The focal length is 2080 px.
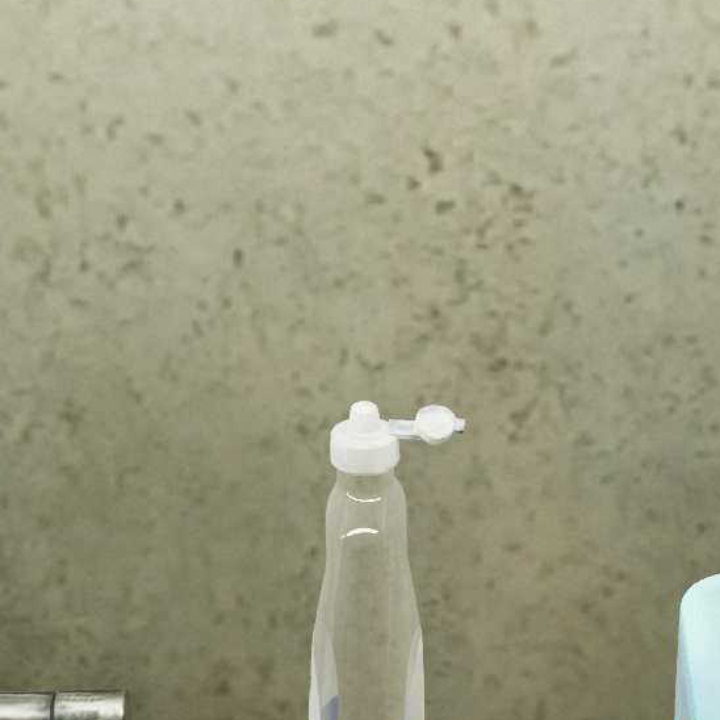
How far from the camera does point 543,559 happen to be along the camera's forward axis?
1.061 metres

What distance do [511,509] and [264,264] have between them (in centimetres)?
17.9

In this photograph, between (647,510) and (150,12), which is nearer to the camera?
(150,12)

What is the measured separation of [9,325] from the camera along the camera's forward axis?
102.3 cm

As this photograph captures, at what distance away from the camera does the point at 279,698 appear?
3.617 feet

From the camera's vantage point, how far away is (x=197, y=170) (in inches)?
38.79

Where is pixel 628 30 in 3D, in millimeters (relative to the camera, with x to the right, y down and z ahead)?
(122, -150, 948)

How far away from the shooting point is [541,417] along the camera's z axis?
102.9 centimetres

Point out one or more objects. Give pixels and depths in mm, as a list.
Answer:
- clear dish soap bottle [360,689]: 965 mm

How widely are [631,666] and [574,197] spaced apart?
26.1cm

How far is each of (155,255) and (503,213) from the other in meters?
0.169

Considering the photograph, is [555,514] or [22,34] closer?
[22,34]

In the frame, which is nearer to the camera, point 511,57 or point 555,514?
point 511,57

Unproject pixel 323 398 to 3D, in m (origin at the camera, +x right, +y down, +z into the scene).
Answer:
(-0.018, 0.019, 1.030)

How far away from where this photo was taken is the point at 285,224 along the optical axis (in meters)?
0.994

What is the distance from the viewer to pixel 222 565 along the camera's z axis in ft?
3.515

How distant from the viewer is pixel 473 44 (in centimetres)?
95.4

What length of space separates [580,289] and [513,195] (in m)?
0.058
